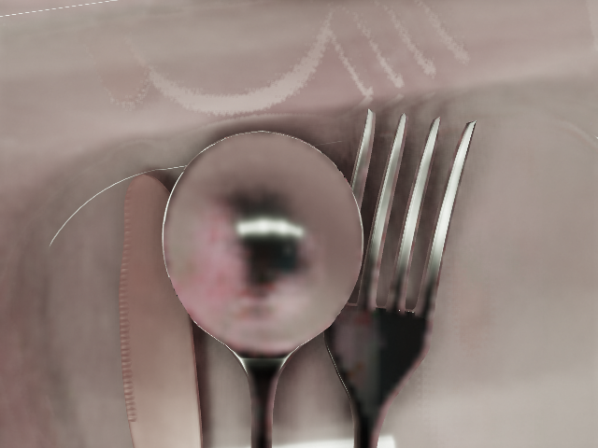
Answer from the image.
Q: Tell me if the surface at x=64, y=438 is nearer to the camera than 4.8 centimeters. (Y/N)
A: N
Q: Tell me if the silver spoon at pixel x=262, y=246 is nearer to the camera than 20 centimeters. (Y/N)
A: Y
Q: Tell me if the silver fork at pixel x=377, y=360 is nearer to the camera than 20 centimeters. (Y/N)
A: Y
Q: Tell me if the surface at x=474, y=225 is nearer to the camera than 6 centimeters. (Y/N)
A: N
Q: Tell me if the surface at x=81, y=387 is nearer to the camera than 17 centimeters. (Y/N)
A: Y
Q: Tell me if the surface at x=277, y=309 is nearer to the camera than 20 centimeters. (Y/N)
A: Y
